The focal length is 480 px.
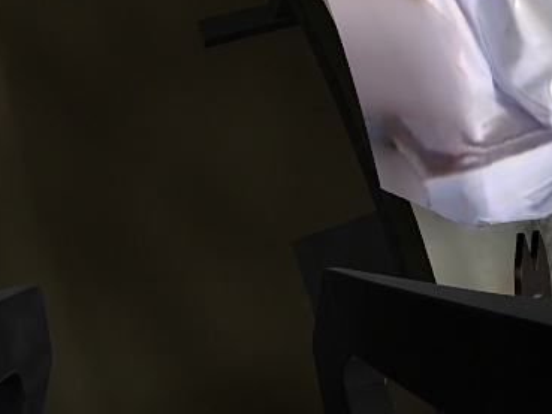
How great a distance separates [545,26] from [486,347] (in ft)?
0.769

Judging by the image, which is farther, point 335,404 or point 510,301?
point 335,404

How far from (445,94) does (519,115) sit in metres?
0.048

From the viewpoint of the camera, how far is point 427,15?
188 mm

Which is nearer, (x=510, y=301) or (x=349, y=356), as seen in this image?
(x=510, y=301)

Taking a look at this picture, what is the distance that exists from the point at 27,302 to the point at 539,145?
0.700ft

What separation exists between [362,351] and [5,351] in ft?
0.137

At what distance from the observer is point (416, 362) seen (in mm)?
42

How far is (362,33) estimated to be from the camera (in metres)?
0.181

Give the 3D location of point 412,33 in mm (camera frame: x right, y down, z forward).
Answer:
(59, -70, 185)

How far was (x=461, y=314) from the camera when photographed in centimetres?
3.6

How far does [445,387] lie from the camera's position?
0.121 ft

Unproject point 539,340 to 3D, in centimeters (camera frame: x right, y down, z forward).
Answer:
(1.7, 0.8, 2.7)

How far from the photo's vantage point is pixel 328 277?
6.7 centimetres

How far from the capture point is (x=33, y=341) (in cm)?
5.8

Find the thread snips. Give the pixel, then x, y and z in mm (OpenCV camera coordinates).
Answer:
(539, 271), at (134, 32, 216)

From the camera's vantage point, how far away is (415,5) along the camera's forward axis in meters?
0.188
